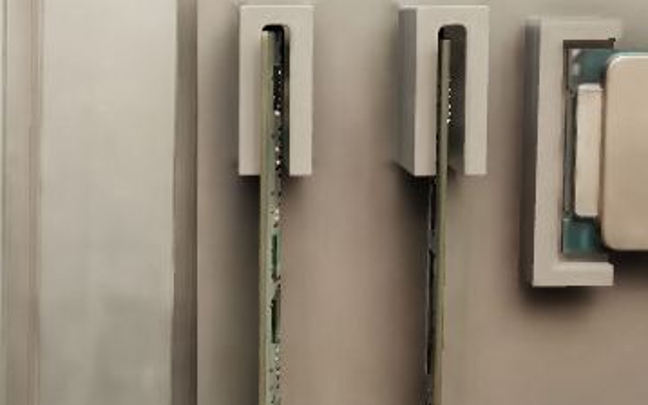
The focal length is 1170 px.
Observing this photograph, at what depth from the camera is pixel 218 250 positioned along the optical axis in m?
0.268

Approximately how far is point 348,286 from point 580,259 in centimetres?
5.2

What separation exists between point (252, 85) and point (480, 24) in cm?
4.8

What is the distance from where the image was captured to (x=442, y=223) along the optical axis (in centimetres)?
24.1

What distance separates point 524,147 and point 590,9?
0.112 feet

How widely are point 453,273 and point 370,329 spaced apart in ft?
0.076

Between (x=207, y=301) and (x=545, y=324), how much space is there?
0.257 feet

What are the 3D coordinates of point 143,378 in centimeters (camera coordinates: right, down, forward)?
(-4.3, 4.2, 27.8)

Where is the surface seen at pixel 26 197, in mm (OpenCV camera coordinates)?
(-72, -1, 282)

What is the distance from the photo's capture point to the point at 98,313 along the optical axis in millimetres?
275

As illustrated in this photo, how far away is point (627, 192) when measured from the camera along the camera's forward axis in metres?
0.258

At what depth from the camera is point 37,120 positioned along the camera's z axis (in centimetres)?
27.9

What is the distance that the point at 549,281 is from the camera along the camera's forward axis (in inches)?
10.33

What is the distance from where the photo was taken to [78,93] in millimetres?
267

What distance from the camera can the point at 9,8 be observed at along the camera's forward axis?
10.80 inches

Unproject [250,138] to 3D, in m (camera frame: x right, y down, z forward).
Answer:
(-0.015, -0.013, 0.241)

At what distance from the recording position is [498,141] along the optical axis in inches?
10.62
